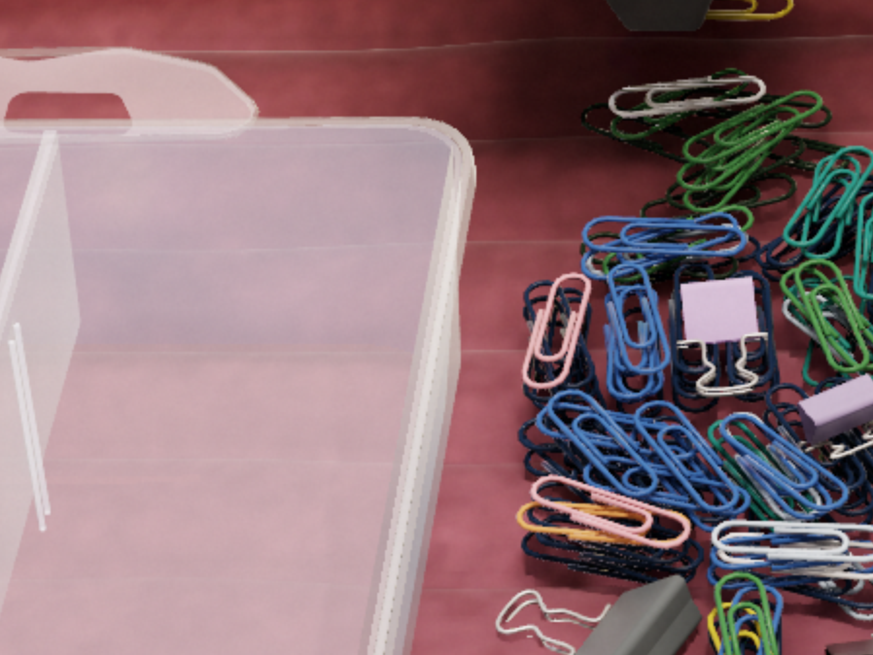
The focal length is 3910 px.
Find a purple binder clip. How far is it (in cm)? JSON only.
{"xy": [704, 315], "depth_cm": 67.4}
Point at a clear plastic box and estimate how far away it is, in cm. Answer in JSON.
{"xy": [148, 506], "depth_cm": 66.5}
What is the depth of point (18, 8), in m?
0.776
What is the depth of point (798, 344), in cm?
69.0
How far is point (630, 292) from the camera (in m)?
0.689
